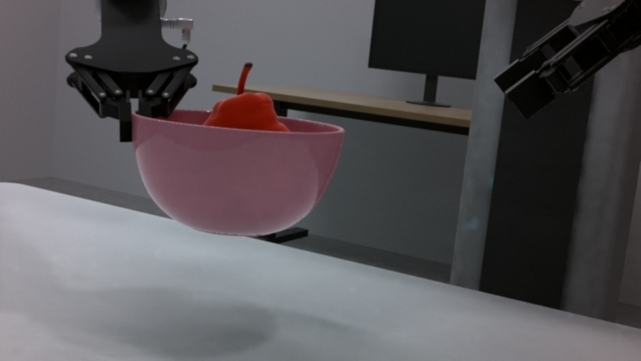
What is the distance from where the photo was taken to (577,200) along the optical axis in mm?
933

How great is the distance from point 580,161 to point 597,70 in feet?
1.575

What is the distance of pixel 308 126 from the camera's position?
0.654m

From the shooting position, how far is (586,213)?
3.051 feet

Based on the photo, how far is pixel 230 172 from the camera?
0.539 m

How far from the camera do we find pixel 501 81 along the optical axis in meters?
0.545

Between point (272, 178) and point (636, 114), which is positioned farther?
point (636, 114)

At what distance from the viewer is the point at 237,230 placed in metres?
0.571

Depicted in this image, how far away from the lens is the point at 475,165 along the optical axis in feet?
3.219

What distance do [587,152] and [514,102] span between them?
1.566ft

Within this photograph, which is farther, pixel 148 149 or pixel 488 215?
pixel 488 215

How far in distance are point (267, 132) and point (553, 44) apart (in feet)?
0.595

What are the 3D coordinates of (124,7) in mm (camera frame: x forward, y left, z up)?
(657, 145, 128)

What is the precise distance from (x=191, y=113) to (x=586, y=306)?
0.505 m

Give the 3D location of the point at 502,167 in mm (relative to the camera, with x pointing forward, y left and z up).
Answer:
(963, -198, 14)

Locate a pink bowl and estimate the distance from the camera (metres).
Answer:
(257,167), 0.540 metres

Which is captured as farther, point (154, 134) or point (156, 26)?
point (156, 26)

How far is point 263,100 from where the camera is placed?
58.4 cm
